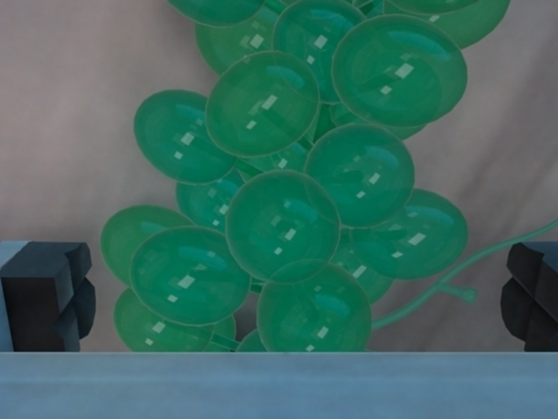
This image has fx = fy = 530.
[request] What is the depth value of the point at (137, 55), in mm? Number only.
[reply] 118
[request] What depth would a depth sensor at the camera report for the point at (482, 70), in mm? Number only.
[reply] 123
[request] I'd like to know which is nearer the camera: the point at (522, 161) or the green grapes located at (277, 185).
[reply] green grapes located at (277, 185)
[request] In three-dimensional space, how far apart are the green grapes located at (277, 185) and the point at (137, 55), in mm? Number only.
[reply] 63
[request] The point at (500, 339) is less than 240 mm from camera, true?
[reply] Yes
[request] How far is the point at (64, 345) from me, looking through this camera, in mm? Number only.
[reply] 84
